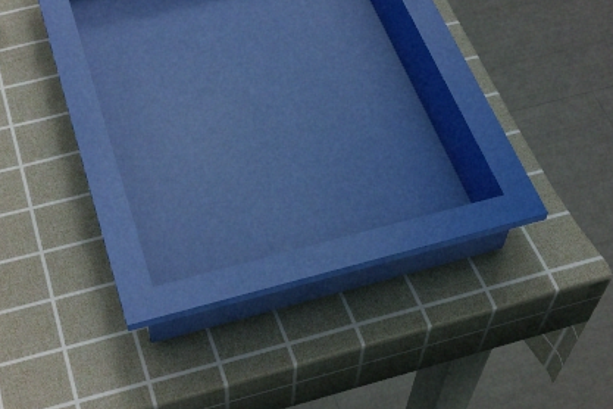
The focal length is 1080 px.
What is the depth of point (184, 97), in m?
0.83
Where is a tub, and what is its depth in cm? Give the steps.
Pixel: (205, 103)
Opposite edges: (76, 139), (452, 37)
Apparent size = √((452 - 76)² + (139 - 37)²) = 390 px
Physical size ≈ 28.4 cm
Distance from the camera = focal length · physical size / apparent size = 1080 · 28.4 / 390 = 78.6 cm
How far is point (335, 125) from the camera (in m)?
0.82
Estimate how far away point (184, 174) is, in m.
0.79
